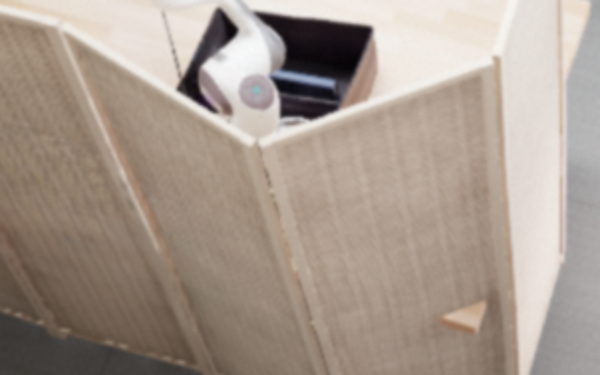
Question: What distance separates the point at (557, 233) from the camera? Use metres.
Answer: The point at (557, 233) sits about 4.98 m away.

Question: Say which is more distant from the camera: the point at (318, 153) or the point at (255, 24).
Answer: The farther one is the point at (255, 24).

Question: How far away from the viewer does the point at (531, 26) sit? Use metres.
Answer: The depth is 3.76 m.

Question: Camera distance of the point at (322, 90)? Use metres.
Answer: Approximately 4.45 m.

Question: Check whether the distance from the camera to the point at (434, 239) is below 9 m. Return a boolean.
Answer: True

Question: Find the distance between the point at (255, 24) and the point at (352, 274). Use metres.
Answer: Approximately 0.55 m.

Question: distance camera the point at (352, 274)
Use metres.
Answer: Its depth is about 4.04 m.

